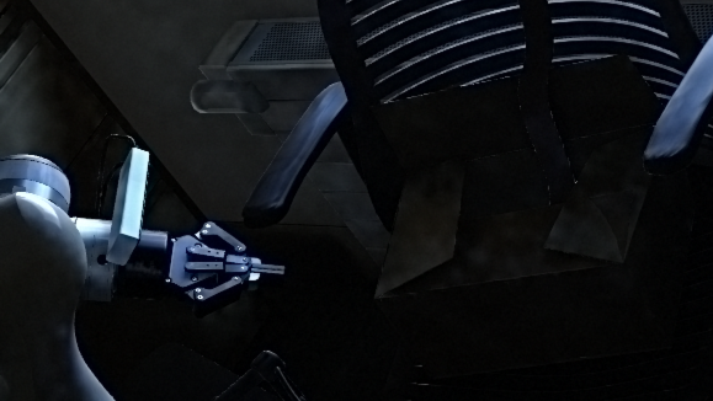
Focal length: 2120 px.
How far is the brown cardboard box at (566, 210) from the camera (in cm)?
238.4
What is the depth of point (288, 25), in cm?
287.8
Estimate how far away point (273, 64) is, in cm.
281.8
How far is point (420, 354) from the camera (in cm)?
238.0
